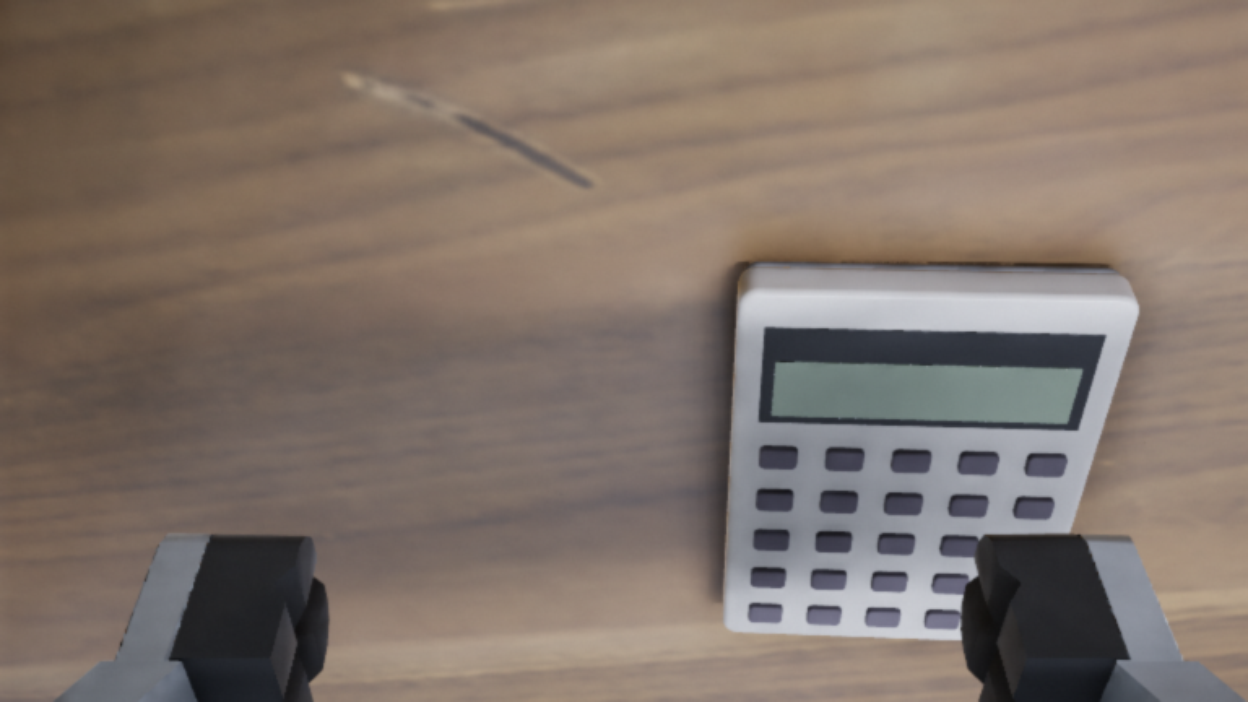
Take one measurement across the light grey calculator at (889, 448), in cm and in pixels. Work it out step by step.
Real size ≈ 5.8 cm
Edges: (731, 442), (1093, 456)
Size in the image = √((1093 − 731)² + (456 − 442)²) = 362 px
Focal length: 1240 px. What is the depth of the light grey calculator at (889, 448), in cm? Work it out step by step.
Depth = focal length × real size ÷ size in the image = 1240 × 5.8 ÷ 362 = 19.9 cm
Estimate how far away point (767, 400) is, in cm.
19.4
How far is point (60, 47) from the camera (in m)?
0.173
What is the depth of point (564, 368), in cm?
20.5
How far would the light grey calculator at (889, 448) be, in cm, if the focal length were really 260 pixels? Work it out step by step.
Depth = focal length × real size ÷ size in the image = 260 × 5.8 ÷ 362 = 4.2 cm
